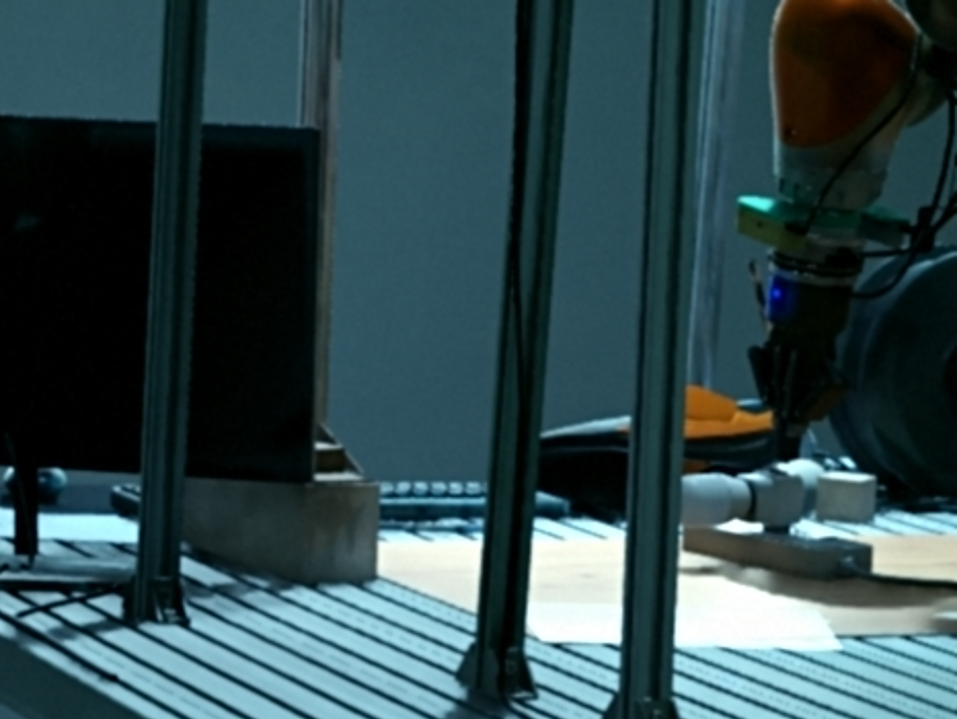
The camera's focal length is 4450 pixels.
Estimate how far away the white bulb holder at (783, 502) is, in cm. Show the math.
Real size ≈ 5.9 cm
Edges: (770, 470), (770, 532)
Size in the image = 532 - 470 = 62 px
Distance from the camera = focal length * real size / size in the image = 4450 * 5.9 / 62 = 423.5 cm
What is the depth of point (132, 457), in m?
3.930
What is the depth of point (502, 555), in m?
3.350
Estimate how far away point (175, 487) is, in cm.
367.9
